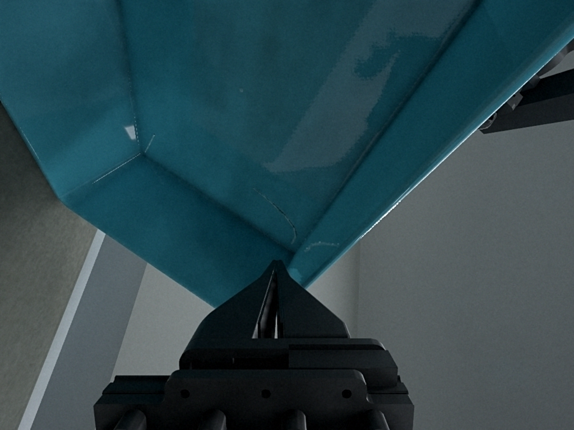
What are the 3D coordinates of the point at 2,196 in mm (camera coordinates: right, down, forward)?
(-211, -14, 210)

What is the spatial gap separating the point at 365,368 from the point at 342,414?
12 mm

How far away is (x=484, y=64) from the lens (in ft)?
0.254

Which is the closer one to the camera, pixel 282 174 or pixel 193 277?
pixel 282 174

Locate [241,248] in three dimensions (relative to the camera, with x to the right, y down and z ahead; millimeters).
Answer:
(-50, 36, 307)

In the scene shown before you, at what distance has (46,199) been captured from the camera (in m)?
0.261

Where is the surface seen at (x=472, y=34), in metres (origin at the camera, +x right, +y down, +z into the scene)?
(0.069, -0.068, 0.106)

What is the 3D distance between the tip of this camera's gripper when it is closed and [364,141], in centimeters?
10.3

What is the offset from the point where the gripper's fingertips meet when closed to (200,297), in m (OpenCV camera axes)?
(-0.078, 0.047, 0.107)

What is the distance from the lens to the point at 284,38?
17.1cm

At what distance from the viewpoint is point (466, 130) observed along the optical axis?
70mm

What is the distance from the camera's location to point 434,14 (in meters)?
0.132

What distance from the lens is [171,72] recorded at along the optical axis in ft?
0.756

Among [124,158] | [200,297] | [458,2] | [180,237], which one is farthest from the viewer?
[124,158]

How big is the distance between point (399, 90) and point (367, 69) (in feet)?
0.071

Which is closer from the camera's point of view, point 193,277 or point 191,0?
point 191,0

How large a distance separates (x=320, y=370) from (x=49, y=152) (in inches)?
11.06

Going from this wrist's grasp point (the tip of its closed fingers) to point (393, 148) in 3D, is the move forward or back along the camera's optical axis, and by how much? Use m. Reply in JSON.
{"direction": "back", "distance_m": 0.035}

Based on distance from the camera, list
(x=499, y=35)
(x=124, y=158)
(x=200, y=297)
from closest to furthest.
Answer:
1. (x=499, y=35)
2. (x=200, y=297)
3. (x=124, y=158)

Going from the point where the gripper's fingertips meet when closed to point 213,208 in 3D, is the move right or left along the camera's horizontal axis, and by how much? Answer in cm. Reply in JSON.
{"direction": "left", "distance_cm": 7.8}

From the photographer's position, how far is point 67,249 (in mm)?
319

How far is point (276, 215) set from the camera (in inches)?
11.46

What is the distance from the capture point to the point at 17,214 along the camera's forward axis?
0.230m

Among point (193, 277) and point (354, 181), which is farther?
point (193, 277)

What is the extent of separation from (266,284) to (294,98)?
13.0cm

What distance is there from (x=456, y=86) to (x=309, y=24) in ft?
0.342

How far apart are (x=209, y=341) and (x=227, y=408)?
1.9 centimetres
